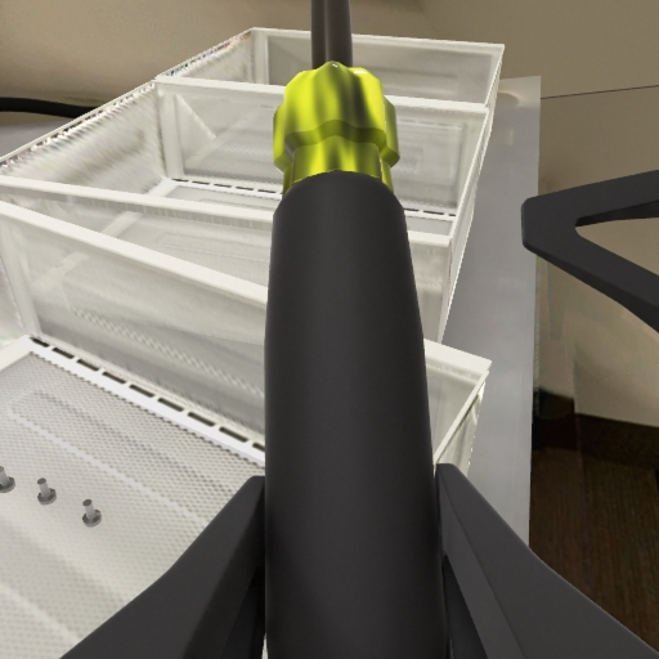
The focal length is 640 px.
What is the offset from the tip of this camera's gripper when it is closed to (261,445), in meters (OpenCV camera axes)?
(-0.042, 0.037, 0.252)

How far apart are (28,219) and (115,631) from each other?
1.169ft

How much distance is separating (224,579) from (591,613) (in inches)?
1.63

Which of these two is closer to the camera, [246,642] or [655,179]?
[246,642]

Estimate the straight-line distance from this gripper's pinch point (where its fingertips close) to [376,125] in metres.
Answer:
0.069

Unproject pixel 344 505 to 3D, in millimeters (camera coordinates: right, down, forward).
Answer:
(2, 25, 93)

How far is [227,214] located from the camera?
1.256ft

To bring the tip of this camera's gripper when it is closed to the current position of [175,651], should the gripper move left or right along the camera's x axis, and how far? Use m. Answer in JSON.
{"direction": "left", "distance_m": 0.019}

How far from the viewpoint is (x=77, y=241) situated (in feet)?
1.191

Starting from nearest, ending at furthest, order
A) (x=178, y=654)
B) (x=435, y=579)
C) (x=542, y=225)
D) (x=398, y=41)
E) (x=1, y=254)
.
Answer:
(x=178, y=654)
(x=435, y=579)
(x=542, y=225)
(x=1, y=254)
(x=398, y=41)

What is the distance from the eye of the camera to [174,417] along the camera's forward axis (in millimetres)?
383

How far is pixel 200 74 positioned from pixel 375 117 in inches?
26.10

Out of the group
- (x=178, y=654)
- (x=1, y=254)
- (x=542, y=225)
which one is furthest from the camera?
(x=1, y=254)

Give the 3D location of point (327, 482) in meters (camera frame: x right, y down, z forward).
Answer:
(0.000, 0.022, 0.094)

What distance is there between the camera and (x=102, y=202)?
1.358 ft

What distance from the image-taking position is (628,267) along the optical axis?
17.8 cm

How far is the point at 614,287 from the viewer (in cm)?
17.6

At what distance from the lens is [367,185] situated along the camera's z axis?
4.53 inches

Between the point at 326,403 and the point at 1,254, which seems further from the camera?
the point at 1,254

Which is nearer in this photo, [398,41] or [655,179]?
[655,179]

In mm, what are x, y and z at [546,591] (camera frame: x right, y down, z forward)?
(23, 28, 68)

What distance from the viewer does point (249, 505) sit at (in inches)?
3.83

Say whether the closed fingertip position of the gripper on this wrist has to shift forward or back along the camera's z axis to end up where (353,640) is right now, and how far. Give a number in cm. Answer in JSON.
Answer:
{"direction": "back", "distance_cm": 2.7}

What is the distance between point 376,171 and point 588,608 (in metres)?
0.082

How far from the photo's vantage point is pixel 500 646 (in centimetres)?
6.7

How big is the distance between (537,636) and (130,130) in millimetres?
616

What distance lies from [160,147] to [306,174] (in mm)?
583
